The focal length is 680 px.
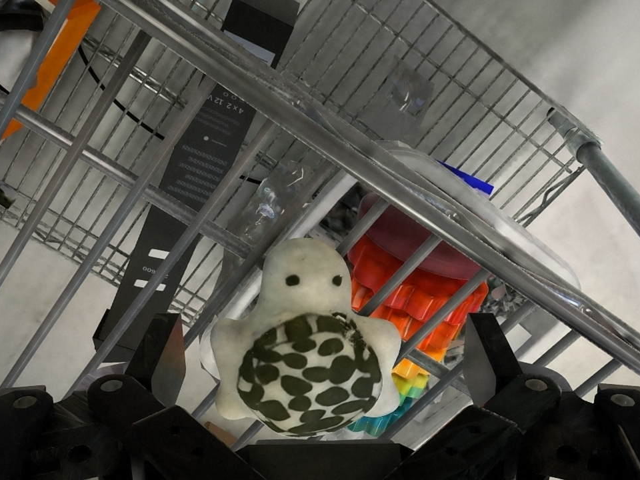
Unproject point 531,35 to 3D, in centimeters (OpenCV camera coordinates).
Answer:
(27.0, -26.3, 86.8)

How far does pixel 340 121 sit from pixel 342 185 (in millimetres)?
482

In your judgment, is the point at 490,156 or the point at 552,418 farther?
the point at 490,156

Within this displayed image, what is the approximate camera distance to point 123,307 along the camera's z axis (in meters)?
0.794

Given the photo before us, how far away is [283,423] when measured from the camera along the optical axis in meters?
0.204

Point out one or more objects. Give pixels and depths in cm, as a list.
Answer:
- white toy (306, 316): 19.5 cm

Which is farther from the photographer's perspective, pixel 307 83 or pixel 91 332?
pixel 91 332

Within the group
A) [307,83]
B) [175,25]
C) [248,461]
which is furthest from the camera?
[307,83]

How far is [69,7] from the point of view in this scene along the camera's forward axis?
0.172 meters

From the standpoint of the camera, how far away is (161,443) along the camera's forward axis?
13.5 centimetres

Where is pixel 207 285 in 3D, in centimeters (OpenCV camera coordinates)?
(-17.8, 7.2, 107.5)

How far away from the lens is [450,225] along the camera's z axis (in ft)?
0.648

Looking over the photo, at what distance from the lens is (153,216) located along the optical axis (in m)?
0.733

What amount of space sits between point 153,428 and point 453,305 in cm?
10.9

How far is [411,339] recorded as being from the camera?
0.223 meters

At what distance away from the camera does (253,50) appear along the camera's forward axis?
64.3cm

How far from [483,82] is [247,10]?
396 millimetres

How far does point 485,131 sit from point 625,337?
0.724 metres
